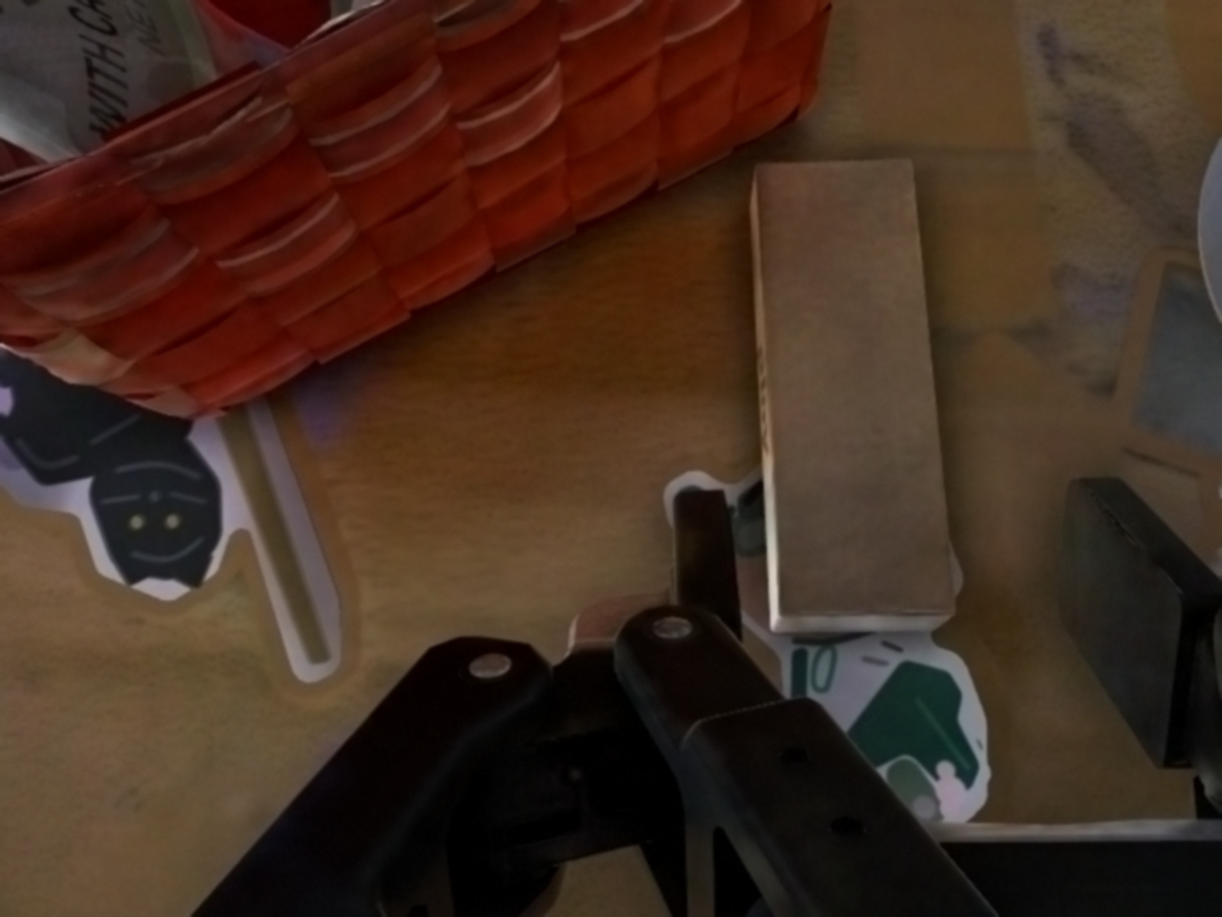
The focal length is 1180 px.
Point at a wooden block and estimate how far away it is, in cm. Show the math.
Pixel: (818, 276)
Opposite edges: (840, 160), (863, 631)
Apparent span = √((863 − 840)² + (631 − 160)²) = 472 px
Physical span ≈ 7.6 cm
Distance = focal length × physical span / apparent span = 1180 × 7.6 / 472 = 19.0 cm
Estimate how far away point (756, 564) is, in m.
0.186
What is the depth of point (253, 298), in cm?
15.7
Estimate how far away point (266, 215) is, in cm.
13.9
